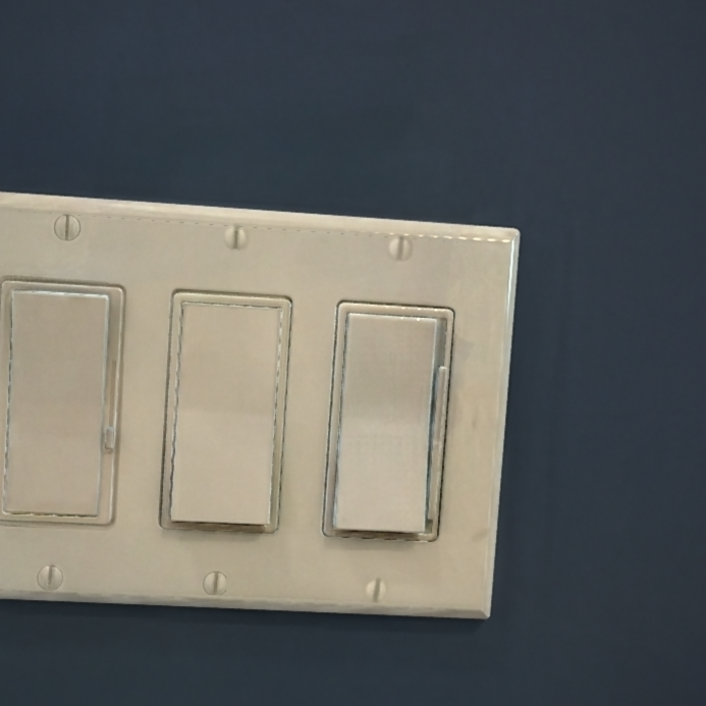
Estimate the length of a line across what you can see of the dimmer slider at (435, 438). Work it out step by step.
Physical size ≈ 4.3 cm
Opposite edges: (430, 519), (441, 366)
Apparent size = sqrt((441 - 430)^2 + (519 - 366)^2) = 153 px
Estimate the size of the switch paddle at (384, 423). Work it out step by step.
Physical size ≈ 6.0 cm
Opposite edges: (378, 530), (391, 315)
Apparent size = sqrt((391 - 378)^2 + (530 - 315)^2) = 215 px
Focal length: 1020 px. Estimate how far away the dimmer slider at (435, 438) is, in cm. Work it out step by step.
Depth = focal length * physical size / apparent size = 1020 * 4.3 / 153 = 28.7 cm
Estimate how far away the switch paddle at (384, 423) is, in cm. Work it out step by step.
Depth = focal length * physical size / apparent size = 1020 * 6.0 / 215 = 28.5 cm
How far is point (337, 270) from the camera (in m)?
0.283
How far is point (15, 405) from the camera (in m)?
0.278
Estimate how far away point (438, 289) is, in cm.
28.5
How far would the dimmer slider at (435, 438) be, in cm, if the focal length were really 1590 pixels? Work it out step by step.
Depth = focal length * physical size / apparent size = 1590 * 4.3 / 153 = 44.7 cm
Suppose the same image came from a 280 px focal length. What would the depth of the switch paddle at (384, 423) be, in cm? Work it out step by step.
Depth = focal length * physical size / apparent size = 280 * 6.0 / 215 = 7.8 cm
